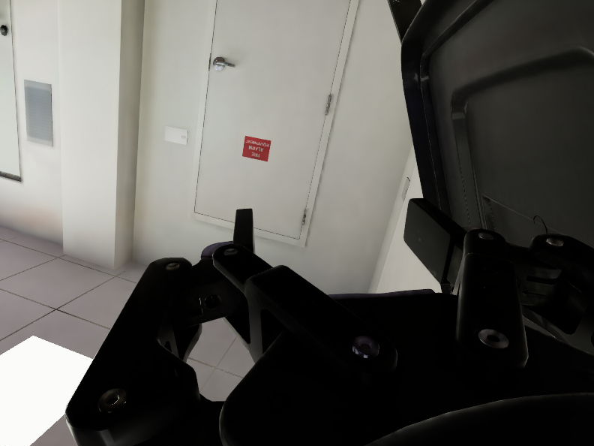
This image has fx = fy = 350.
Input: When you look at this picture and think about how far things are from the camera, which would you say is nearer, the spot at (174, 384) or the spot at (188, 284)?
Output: the spot at (174, 384)
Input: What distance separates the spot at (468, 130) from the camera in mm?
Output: 441 mm
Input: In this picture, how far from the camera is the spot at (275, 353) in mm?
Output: 77 mm
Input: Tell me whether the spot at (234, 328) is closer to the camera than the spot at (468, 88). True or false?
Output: true
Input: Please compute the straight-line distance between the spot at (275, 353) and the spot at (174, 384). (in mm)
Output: 22 mm
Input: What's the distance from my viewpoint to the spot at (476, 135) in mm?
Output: 425 mm
